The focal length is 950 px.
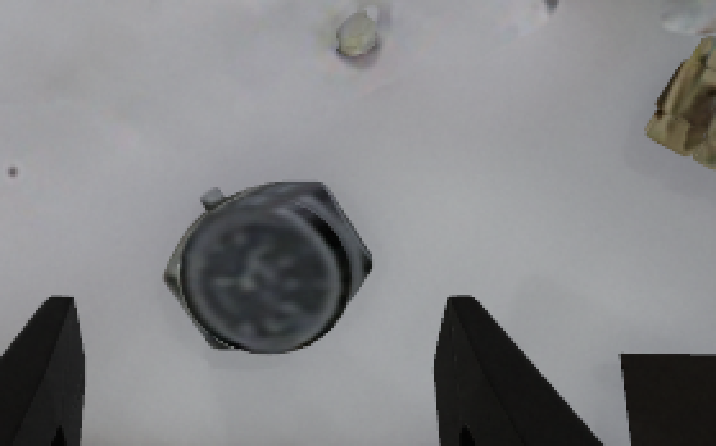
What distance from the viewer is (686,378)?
0.156 metres

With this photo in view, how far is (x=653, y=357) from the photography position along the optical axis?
0.154m

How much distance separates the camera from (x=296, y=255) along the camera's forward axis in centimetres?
13.7

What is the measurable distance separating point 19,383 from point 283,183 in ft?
0.190

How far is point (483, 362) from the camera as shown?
0.325ft

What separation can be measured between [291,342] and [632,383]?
0.178ft

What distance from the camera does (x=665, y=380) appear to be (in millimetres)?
155

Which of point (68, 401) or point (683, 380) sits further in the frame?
point (683, 380)

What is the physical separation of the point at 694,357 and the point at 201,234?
79 mm

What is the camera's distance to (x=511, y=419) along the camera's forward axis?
9.0cm

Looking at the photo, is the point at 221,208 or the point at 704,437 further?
the point at 704,437

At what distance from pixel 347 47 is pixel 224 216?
0.030 metres

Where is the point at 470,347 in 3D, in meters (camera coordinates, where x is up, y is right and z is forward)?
(-0.013, 0.012, 0.103)

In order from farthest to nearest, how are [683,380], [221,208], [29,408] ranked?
[683,380] > [221,208] > [29,408]

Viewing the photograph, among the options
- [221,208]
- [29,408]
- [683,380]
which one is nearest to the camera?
[29,408]

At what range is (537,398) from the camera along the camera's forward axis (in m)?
0.093

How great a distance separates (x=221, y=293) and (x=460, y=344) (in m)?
0.045

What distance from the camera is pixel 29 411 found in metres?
0.087

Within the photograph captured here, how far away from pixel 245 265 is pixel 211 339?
0.015 meters

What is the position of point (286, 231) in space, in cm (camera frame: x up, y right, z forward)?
(-0.1, -1.0, 13.6)

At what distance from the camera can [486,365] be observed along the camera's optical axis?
99 mm

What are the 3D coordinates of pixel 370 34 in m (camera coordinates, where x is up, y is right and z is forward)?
(0.027, 0.002, 0.134)
